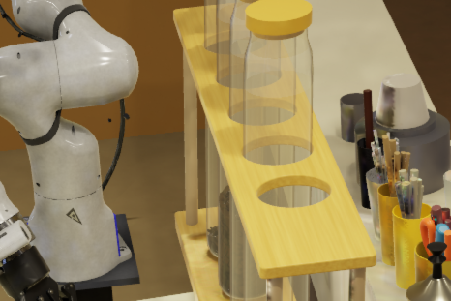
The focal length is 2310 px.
From the lens, the white tapered container at pixel (401, 102) is about 3.4 metres away.
The direct distance between the white tapered container at pixel (401, 102) and the empty glass tube jar at pixel (280, 59) works out to 0.4 metres.
